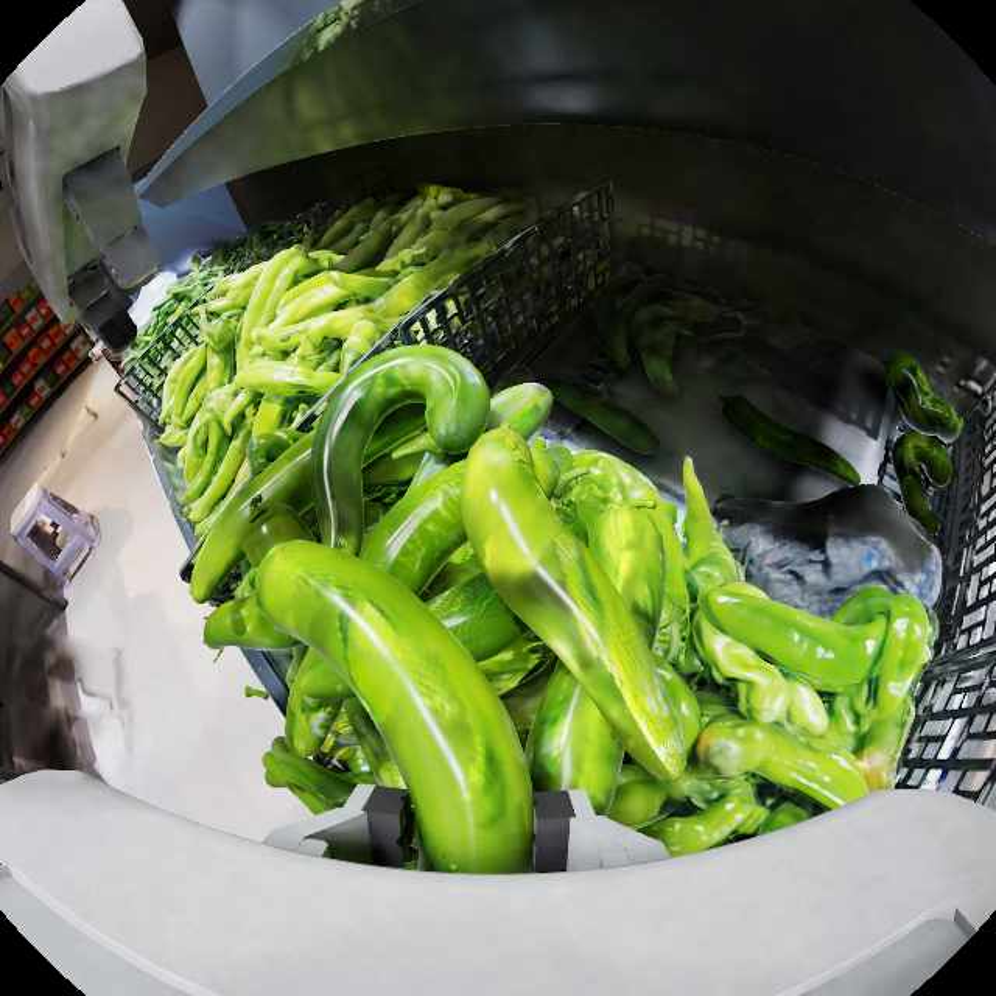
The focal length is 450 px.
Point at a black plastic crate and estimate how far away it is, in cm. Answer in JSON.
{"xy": [578, 346], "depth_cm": 56.5}
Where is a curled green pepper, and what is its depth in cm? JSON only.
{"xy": [904, 458], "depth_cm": 33.8}
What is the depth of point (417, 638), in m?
0.111
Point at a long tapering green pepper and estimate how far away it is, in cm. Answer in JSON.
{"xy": [613, 651], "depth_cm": 14.1}
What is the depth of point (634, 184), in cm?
52.6
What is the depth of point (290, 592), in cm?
12.2
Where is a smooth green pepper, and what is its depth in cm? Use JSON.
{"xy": [363, 623], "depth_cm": 11.3}
